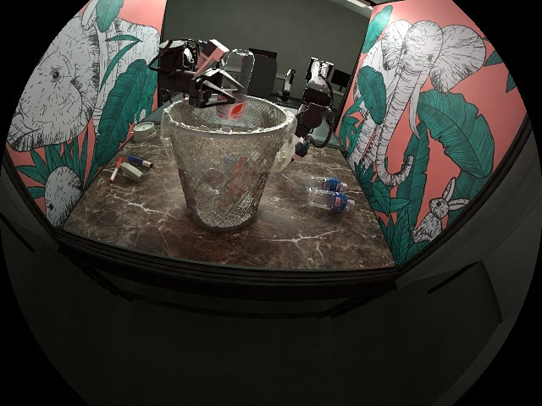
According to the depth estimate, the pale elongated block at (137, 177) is 0.519m from the camera.
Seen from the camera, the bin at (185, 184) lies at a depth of 0.385m.
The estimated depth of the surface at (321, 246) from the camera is 0.515m.
